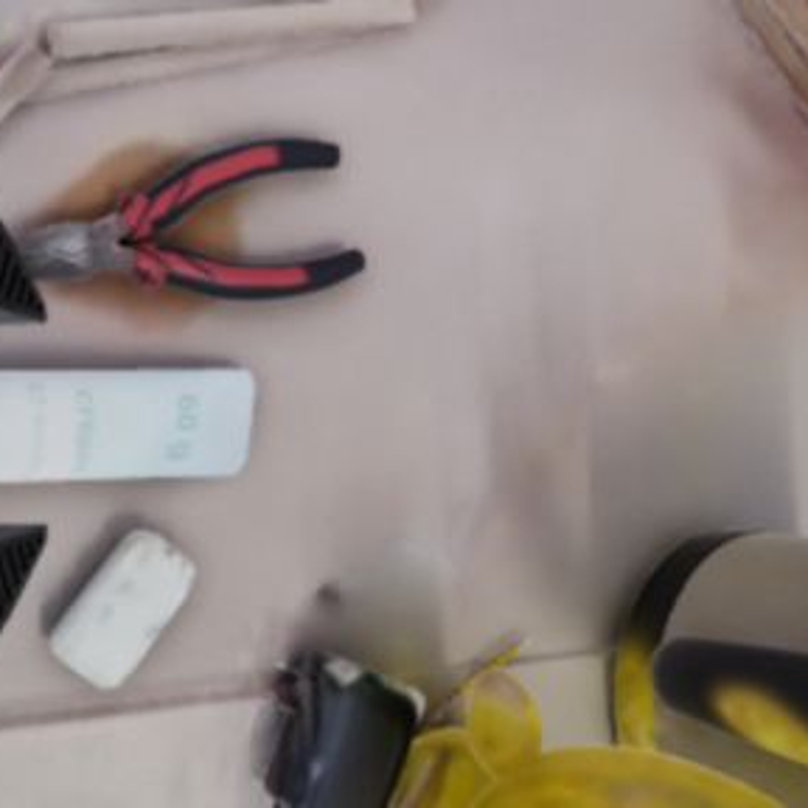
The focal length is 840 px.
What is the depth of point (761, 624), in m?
0.355
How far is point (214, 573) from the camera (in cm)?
31.0
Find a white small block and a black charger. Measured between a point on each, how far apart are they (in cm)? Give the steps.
White small block: at (102, 618), depth ≈ 27.1 cm
Black charger: at (332, 739), depth ≈ 29.3 cm
Offset in the image plane ≈ 8.9 cm
Depth offset = 29.3 − 27.1 = 2.2 cm
Straight-line distance = √(offset in the image plane² + depth offset²) = √(8.9² + 2.2²) = 9.2 cm
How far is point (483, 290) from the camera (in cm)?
37.9
